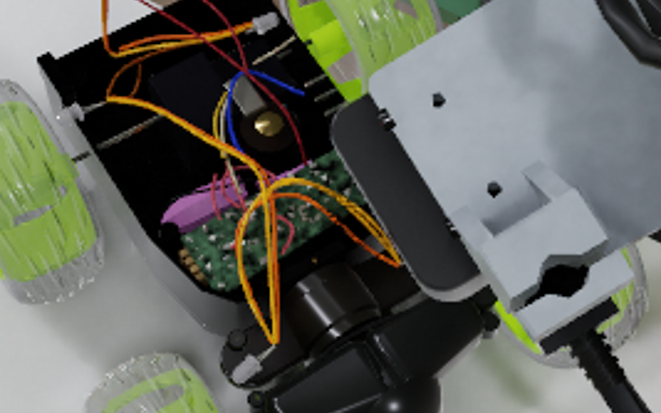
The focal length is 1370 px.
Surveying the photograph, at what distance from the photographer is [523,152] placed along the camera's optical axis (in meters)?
0.25

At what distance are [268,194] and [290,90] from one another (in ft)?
0.15

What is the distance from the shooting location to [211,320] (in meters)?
0.41

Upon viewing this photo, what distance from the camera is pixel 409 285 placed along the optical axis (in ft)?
1.35

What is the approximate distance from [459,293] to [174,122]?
182 mm

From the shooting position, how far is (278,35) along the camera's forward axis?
0.45 m

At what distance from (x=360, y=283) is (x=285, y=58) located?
9.0cm

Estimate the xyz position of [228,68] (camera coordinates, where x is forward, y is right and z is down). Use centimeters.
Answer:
(43.8, -3.2, -4.4)

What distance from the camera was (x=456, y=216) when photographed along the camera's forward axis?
248mm

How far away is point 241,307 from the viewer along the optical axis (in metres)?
0.40

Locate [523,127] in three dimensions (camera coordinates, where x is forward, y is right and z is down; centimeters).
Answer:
(25.1, 3.6, -1.5)

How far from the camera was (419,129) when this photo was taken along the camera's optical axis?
0.25m

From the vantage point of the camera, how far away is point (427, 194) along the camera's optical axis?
258 mm

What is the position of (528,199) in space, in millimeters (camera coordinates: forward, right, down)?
(248, 36, -1)

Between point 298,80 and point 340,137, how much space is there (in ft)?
0.59

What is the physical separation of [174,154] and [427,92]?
0.658ft

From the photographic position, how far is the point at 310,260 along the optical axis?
1.360ft
